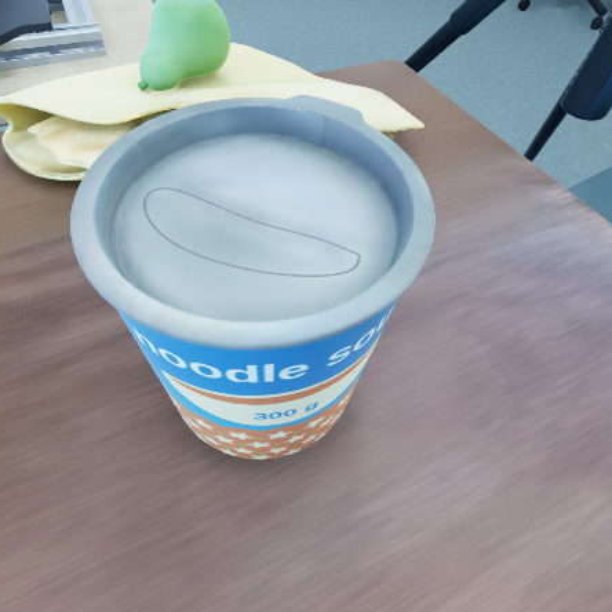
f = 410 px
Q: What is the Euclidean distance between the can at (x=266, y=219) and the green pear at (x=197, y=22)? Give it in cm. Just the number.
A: 16.1
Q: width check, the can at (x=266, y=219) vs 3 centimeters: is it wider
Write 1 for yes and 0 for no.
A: 1
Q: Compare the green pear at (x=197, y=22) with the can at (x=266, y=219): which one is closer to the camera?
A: can
